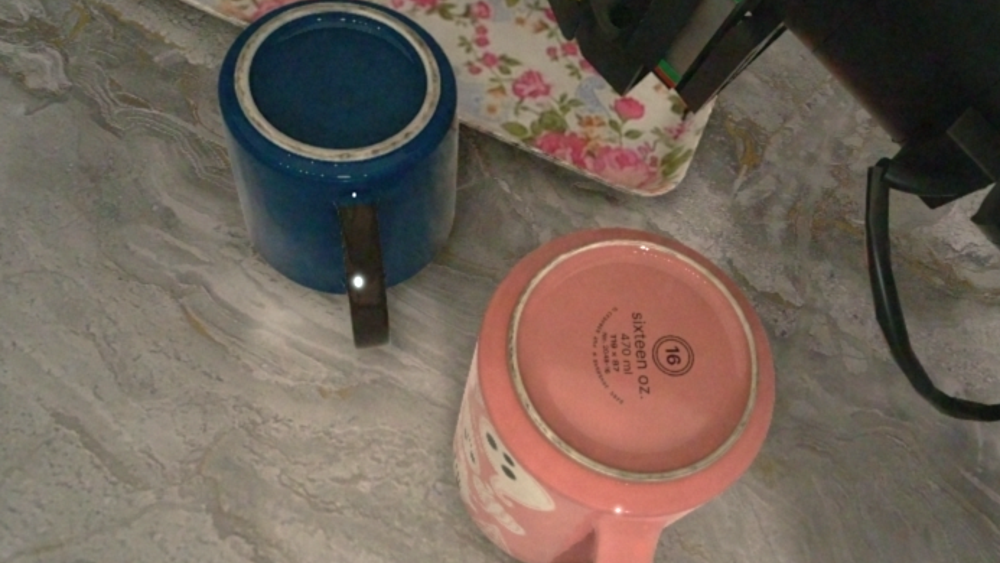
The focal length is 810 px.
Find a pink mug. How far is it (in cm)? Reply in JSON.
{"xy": [554, 430], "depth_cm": 20.9}
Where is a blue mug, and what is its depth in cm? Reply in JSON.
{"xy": [345, 87], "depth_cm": 28.7}
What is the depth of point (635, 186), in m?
0.384
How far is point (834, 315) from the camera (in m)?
0.379
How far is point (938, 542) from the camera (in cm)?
34.0
